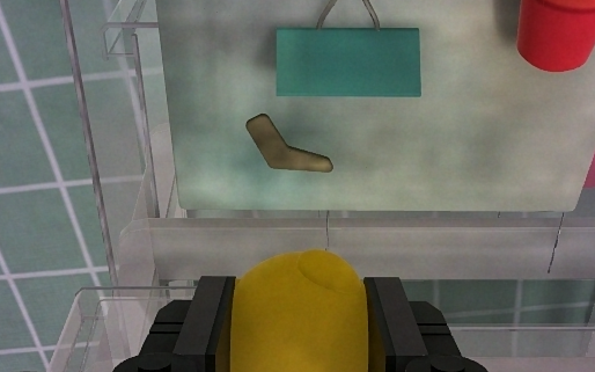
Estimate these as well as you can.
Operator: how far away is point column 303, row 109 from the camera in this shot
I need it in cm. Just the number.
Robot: 22.4
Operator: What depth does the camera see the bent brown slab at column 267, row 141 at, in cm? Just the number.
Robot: 22.7
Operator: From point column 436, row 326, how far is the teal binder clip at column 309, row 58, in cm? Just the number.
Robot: 9.1
